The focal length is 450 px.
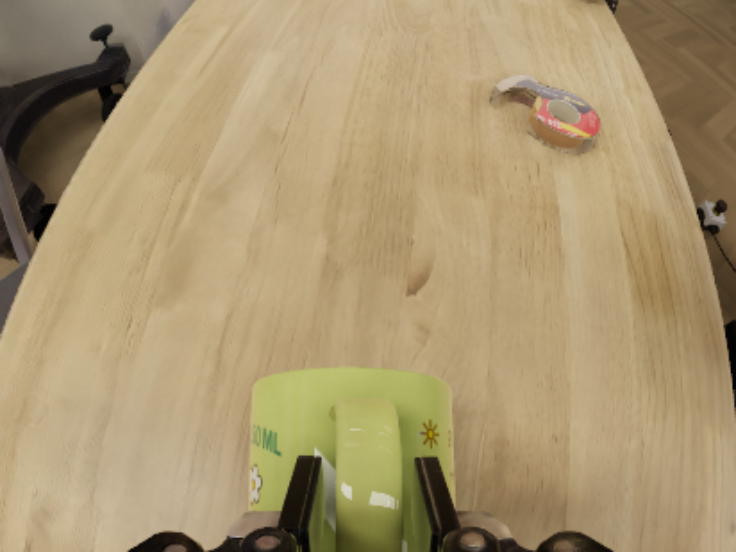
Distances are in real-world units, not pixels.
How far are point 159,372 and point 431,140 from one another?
0.801 ft

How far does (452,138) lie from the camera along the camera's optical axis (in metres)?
0.32

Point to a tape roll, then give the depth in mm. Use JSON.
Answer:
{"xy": [579, 133], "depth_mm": 310}

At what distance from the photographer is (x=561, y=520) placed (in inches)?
7.89

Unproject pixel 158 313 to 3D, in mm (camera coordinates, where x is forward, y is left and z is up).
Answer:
(252, 127, -22)

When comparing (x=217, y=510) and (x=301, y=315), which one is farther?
(x=301, y=315)

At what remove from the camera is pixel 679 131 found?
1361 millimetres

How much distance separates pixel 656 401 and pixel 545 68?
0.31m

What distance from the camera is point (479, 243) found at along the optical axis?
0.919ft

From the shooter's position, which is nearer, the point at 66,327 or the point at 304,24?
the point at 66,327

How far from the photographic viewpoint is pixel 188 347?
24.3 cm

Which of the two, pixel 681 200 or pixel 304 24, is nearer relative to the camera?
pixel 681 200

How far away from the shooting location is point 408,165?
0.31m

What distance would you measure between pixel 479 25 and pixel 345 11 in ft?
0.46

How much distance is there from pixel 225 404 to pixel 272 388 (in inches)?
3.38

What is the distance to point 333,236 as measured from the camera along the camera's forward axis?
28.0cm

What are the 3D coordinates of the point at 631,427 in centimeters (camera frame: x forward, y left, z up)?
(22.4, -15.6, -8.8)

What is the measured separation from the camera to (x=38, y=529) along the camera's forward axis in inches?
7.24
